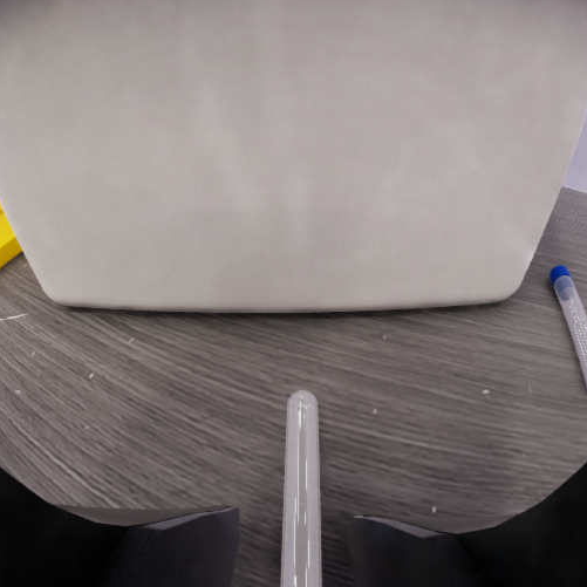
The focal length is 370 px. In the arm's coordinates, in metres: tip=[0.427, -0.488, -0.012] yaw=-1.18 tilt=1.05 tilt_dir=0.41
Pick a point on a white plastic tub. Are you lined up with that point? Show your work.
White plastic tub: at (432, 81)
Going straight down, the gripper lands at: (295, 522)
Offset right in the picture ≈ 0.046 m
Offset up in the picture ≈ 0.090 m
Picture right, in the arm's axes = (cos(yaw), sin(yaw)) = (cos(-1.18), sin(-1.18)) = (0.381, -0.925)
Picture up, in the arm's axes = (-sin(yaw), cos(yaw)) = (0.925, 0.381)
Move = offset right × picture right + offset up × picture up = 0.046 × (0.381, -0.925) + 0.090 × (0.925, 0.381) = (0.101, -0.008) m
Target = tip + move = (0.427, -0.488) + (0.101, -0.008) = (0.528, -0.496) m
Distance to move = √(0.101² + (-0.008)²) = 0.101 m
Lined up (within 0.02 m)? 0.101 ≥ 0.02, so no
